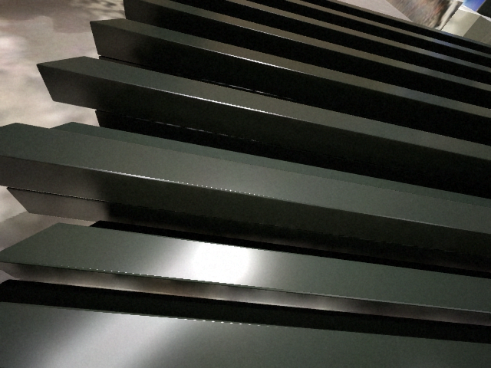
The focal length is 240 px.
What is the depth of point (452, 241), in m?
0.06
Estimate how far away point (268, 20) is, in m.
0.12
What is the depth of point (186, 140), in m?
0.07
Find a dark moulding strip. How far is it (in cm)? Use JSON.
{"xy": [407, 217], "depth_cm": 5.0}
